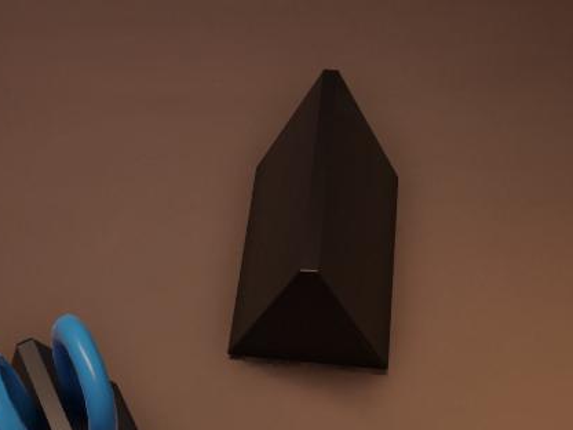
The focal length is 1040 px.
Question: How long is the black triangular block at column 332, row 262 in reality? Give it in cm.
Answer: 5.8

Question: 1 centimetre wide hole, the black triangular block at column 332, row 262 pass or not
(yes/no)
Answer: No

Question: The binder clip at column 44, row 418 from the black triangular block at column 332, row 262, distance? Give it in cm.
Answer: 5.8

